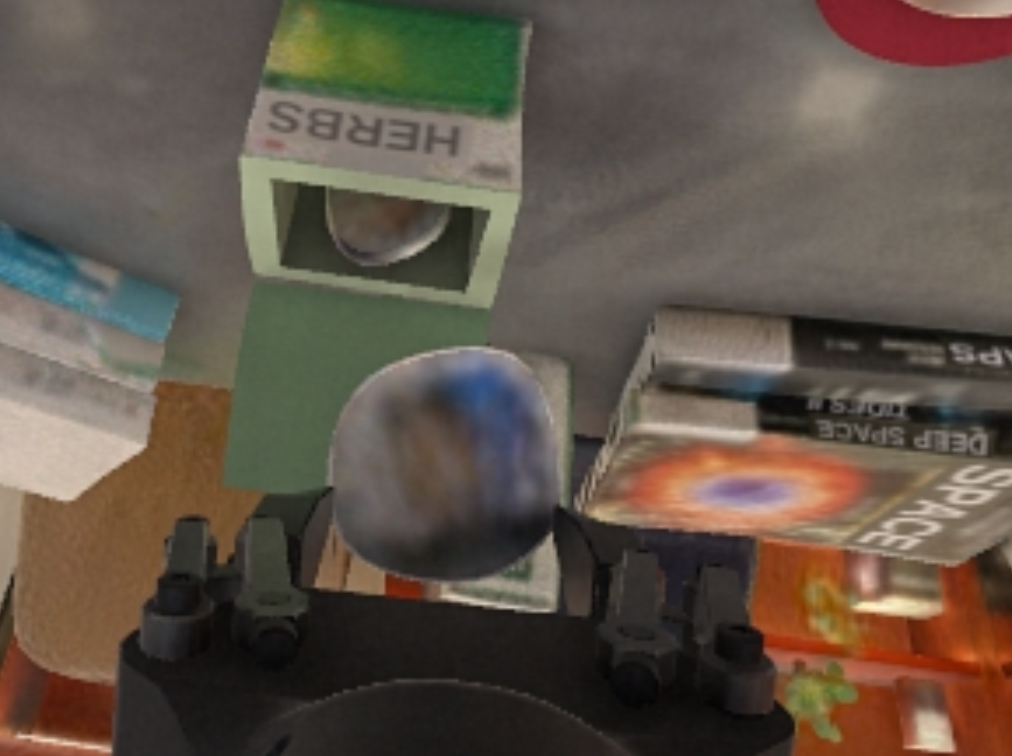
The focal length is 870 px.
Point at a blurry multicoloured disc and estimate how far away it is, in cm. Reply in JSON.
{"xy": [460, 477], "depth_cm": 23.4}
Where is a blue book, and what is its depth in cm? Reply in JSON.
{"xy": [61, 278], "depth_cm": 44.0}
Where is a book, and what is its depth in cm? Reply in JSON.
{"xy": [667, 460], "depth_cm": 46.9}
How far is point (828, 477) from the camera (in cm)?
46.3
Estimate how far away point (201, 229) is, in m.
0.419
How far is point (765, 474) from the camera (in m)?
0.470
